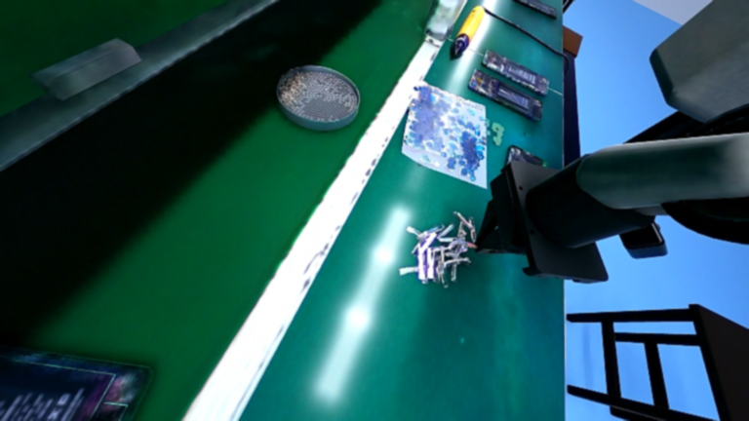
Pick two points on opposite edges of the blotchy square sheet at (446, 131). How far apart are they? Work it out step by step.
Actual size: about 14.6 cm
Opposite edges: (407, 118), (486, 146)
Size in the image = sqrt((486 - 407)^2 + (146 - 118)^2) = 84 px
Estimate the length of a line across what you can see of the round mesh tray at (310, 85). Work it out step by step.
Actual size: about 12.2 cm
Opposite edges: (276, 97), (359, 97)
Size in the image = 359 - 276 = 83 px
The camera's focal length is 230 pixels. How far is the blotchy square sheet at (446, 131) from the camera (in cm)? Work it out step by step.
Distance from the camera = focal length * actual size / size in the image = 230 * 14.6 / 84 = 40.0 cm
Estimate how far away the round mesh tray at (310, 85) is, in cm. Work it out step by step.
Distance from the camera = focal length * actual size / size in the image = 230 * 12.2 / 83 = 33.8 cm
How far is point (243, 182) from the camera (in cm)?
27.0
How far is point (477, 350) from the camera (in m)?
0.248
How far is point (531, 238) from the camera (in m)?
0.174
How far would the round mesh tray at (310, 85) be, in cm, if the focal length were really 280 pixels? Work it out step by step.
Distance from the camera = focal length * actual size / size in the image = 280 * 12.2 / 83 = 41.2 cm
